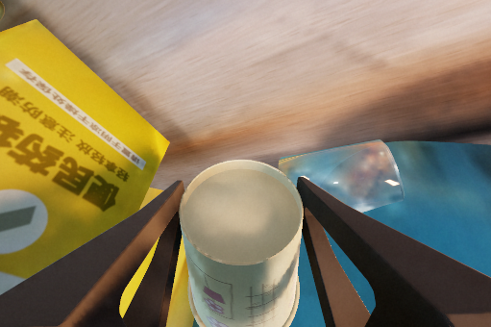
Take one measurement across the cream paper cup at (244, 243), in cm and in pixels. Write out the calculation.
Physical size ≈ 4.8 cm
Endpoints: (183, 243), (300, 243)
Size in pixels = 300 − 183 = 117 px
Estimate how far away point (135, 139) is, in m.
0.20
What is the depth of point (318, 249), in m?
0.09
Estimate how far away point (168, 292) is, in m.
0.09
